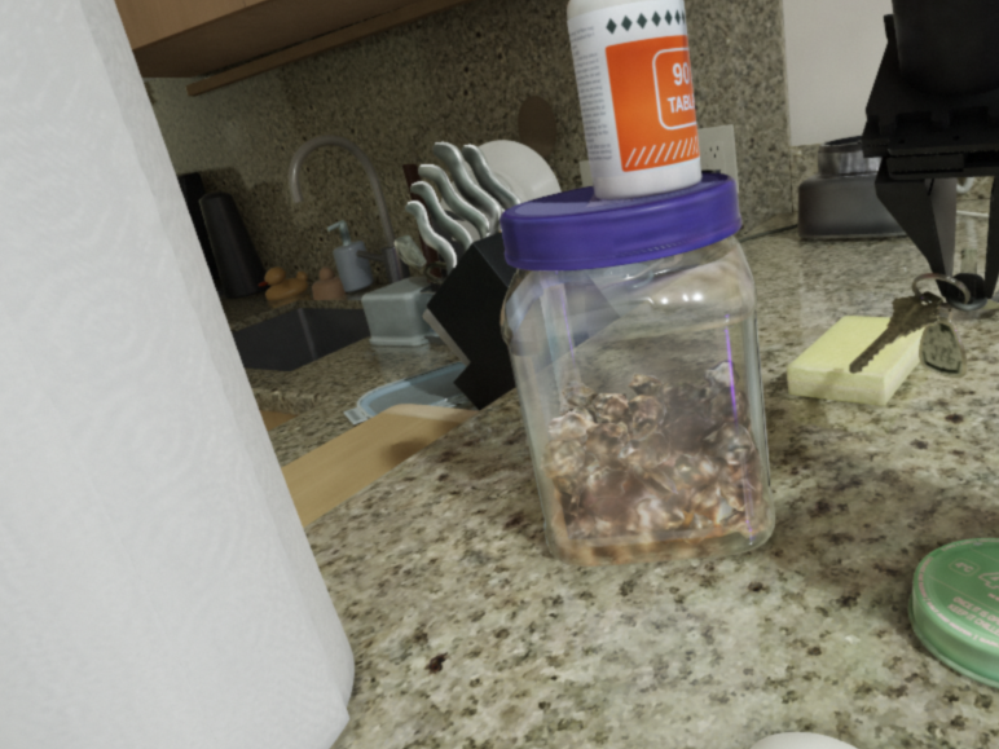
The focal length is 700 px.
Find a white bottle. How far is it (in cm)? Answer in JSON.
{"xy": [632, 153], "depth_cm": 29.9}
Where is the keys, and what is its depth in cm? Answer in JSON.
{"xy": [942, 348], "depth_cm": 36.4}
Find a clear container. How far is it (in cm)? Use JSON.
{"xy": [661, 364], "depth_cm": 30.3}
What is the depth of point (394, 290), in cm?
120.5
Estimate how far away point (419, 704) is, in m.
0.28
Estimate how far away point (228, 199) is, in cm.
182.7
